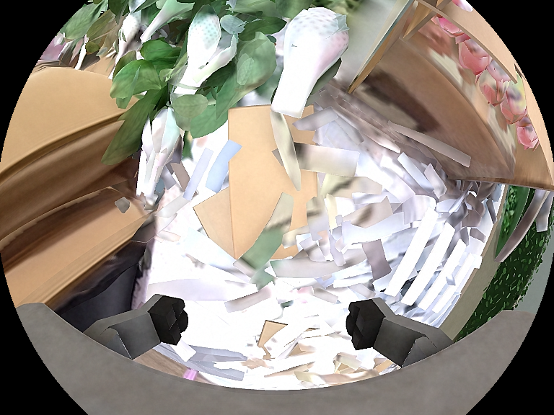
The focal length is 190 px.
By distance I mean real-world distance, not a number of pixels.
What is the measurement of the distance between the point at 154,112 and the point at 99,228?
0.10 meters

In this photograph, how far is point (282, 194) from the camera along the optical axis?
15.0cm

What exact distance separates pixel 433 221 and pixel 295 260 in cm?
12.4

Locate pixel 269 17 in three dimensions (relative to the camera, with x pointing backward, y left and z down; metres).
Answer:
(-0.098, 0.006, -0.148)

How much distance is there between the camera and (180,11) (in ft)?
0.28

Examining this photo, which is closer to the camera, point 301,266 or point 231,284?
point 301,266

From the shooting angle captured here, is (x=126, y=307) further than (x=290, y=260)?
Yes

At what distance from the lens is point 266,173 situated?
5.93 inches

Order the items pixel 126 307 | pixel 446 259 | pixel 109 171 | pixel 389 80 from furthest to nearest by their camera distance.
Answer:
1. pixel 126 307
2. pixel 446 259
3. pixel 109 171
4. pixel 389 80

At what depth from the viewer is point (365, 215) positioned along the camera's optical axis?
150 mm

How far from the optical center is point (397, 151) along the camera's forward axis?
0.460ft

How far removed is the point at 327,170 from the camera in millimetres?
143

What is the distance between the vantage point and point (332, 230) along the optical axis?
0.15 meters

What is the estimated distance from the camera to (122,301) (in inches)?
6.33

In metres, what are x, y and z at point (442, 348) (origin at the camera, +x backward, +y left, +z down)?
(-0.033, -0.052, 0.044)

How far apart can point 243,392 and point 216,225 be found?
14.3 centimetres

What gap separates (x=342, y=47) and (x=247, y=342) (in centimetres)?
26.8
